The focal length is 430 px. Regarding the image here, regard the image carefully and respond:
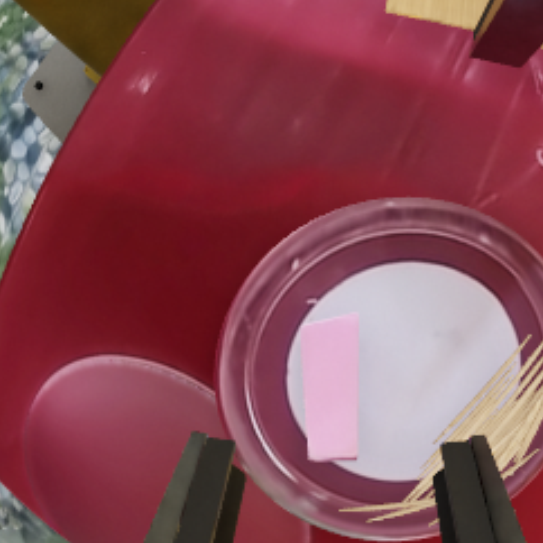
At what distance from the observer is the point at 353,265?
0.547 feet

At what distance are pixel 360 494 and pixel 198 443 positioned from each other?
94 mm

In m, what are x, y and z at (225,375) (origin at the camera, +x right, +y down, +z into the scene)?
(-0.019, 0.042, 0.171)

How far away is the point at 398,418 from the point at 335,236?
0.260 feet

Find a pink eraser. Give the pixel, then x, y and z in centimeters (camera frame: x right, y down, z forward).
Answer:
(324, 375), at (1.8, 4.0, 15.9)

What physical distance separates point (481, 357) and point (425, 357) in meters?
0.023

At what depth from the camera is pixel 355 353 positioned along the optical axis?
15.7cm

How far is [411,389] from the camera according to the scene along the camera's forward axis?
6.45 inches

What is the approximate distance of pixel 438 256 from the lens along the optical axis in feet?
0.527

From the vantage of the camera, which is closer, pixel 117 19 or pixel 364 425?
pixel 364 425

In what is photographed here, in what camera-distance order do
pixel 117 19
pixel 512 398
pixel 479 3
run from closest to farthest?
pixel 479 3, pixel 512 398, pixel 117 19

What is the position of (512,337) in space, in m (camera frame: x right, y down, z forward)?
(0.095, 0.032, 0.156)

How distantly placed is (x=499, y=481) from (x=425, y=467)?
0.083m

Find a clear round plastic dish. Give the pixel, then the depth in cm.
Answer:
(434,339), 16.2 cm

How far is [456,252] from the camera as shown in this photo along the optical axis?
15.9cm

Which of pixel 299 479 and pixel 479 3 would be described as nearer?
pixel 479 3

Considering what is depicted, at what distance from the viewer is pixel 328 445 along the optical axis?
160 millimetres

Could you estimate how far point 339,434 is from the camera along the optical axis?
15.9cm

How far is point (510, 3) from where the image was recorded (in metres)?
0.090
